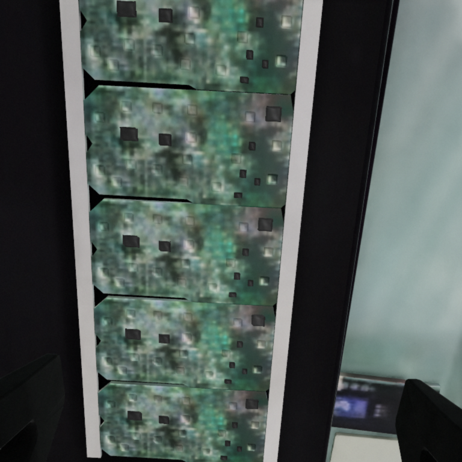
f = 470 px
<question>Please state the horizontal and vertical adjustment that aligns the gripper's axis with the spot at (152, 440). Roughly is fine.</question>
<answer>Left by 1 inch, then down by 2 inches.</answer>
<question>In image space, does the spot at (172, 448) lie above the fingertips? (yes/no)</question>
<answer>No.</answer>
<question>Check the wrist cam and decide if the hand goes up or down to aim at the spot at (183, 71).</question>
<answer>Up.</answer>
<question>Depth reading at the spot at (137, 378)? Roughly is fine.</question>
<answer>6 inches.</answer>
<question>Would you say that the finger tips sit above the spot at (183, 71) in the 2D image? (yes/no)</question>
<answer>No.</answer>
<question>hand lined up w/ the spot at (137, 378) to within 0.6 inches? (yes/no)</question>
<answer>No.</answer>
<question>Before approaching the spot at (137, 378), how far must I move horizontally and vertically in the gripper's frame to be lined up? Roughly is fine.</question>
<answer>Move 1 inch to the left and 1 inch down.</answer>
